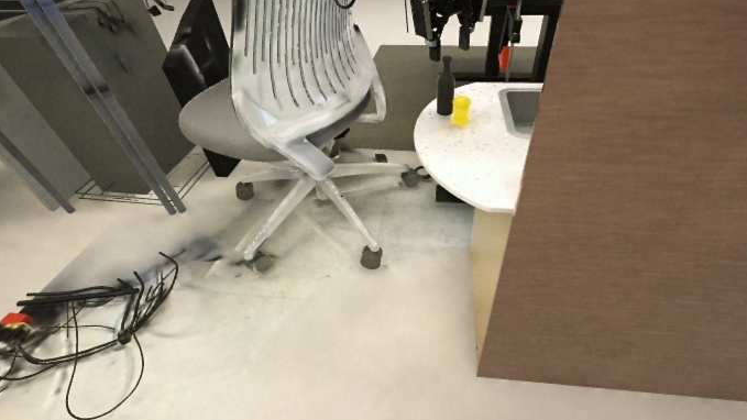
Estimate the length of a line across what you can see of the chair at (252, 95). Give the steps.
True size: about 55.3 cm
Edge pixels: (183, 107), (378, 76)
Size in pixels = sqrt((378 - 183)^2 + (107 - 76)^2) = 197 px
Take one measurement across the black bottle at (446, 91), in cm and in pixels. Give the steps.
True size: about 10.9 cm
Edge pixels: (446, 56), (446, 115)
Size in pixels = 115 - 56 = 59 px
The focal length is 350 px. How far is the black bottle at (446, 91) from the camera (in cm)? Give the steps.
Depth = focal length * true size / size in pixels = 350 * 10.9 / 59 = 64.7 cm
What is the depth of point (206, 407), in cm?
80.8
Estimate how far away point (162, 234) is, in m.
1.220
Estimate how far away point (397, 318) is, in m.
0.954
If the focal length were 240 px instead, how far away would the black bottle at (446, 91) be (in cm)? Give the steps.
Depth = focal length * true size / size in pixels = 240 * 10.9 / 59 = 44.3 cm
